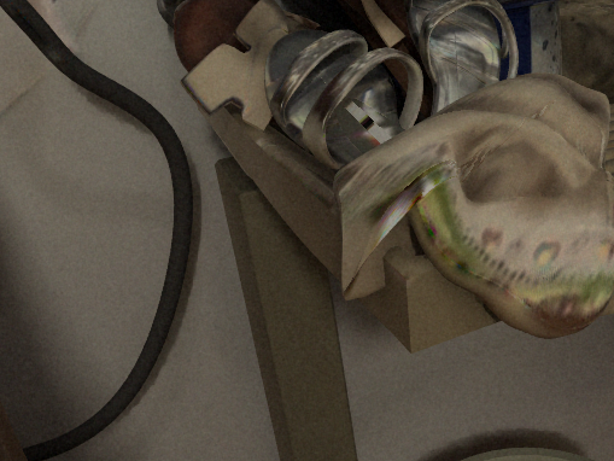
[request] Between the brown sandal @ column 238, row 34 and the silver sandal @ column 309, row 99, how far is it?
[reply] 8.4cm
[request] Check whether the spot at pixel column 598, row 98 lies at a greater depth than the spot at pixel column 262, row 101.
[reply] no
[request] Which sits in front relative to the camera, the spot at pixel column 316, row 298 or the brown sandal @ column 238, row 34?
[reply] the brown sandal @ column 238, row 34
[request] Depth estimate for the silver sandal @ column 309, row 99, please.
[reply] 57.5cm
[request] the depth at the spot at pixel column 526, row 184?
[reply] 35.6cm
